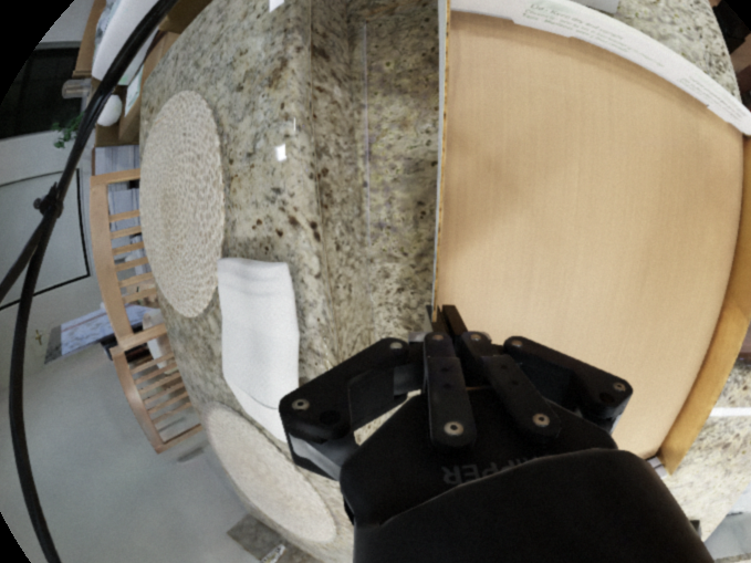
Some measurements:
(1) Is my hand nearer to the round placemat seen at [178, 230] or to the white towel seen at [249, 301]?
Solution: white towel
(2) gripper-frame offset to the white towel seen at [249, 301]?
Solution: left by 17.4 cm, down by 3.4 cm, forward by 12.6 cm
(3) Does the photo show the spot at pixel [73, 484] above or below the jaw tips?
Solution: below
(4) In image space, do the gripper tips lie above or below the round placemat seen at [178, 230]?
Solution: below
